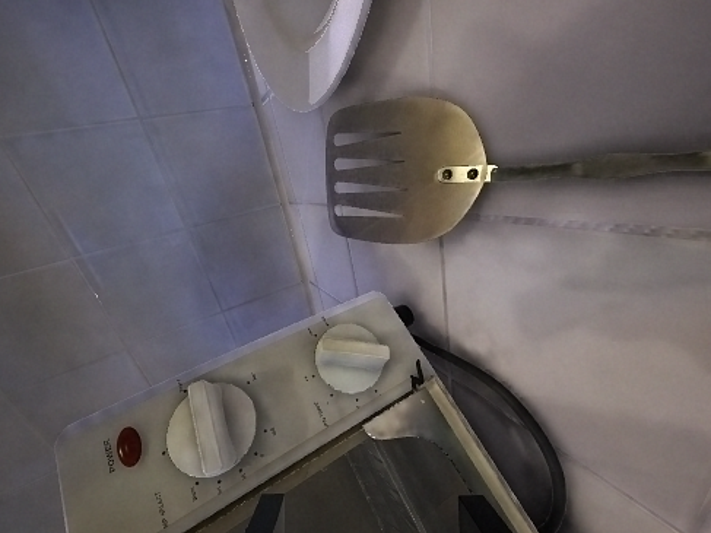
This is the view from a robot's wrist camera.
What move do the gripper fingers need, in their own frame, to reach the spatula at (435, 174)? -> Right: 36 mm, up: 125 mm, forward: 36 mm
Relative to the claw's center line in the wrist camera, how far up or down is the surface at (159, 202)? -> Up: 182 mm
whats the distance to the surface at (225, 136) from the gripper fingers -> ~362 mm
How far from the camera would you say the surface at (159, 202) is? -> ~308 mm
From the wrist cam's point of view, where is the surface at (437, 345) relative to the gripper's aim, horizontally and vertically? -> Right: 59 mm, up: 40 mm
What is the forward (approach-axis) distance from the jaw tips to the surface at (437, 345)? -> ~110 mm
How much lateral travel brings the tool tip in line with the surface at (159, 202)? -> Left: 203 mm
